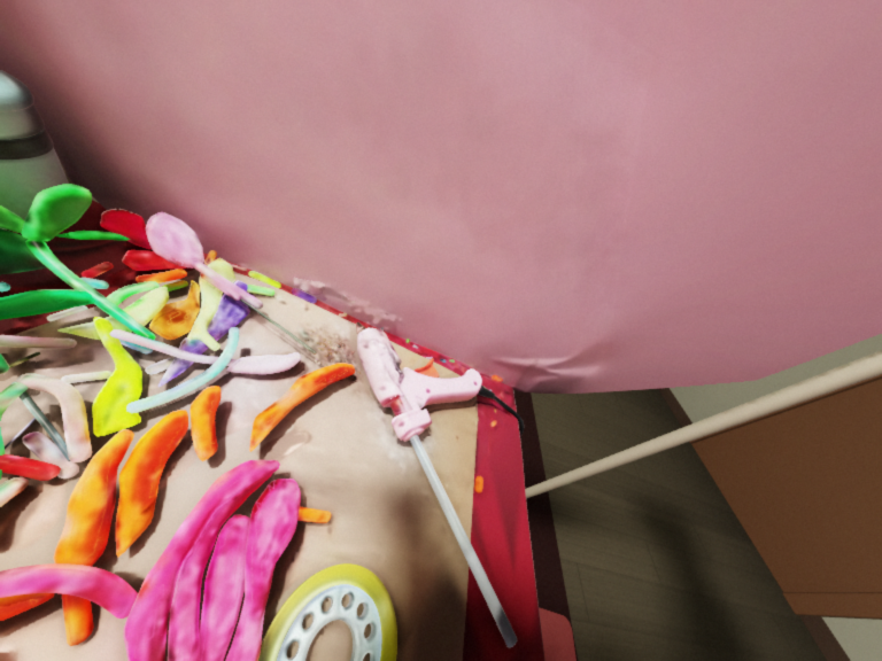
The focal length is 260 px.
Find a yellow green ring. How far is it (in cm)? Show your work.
Location: (345, 574)
Edges: (277, 612), (394, 612)
Size in pixels = 394 - 277 = 117 px
Actual size ≈ 6.0 cm
Distance from the camera = focal length × actual size / size in pixels = 260 × 6.0 / 117 = 13.3 cm
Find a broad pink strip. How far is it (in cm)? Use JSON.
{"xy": [258, 557], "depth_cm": 12.5}
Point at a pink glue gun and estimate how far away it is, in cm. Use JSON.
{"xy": [386, 386], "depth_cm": 21.6}
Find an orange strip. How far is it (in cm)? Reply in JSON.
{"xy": [138, 464], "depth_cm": 13.2}
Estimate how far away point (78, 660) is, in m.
0.102
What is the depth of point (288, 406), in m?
0.180
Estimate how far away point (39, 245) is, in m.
0.162
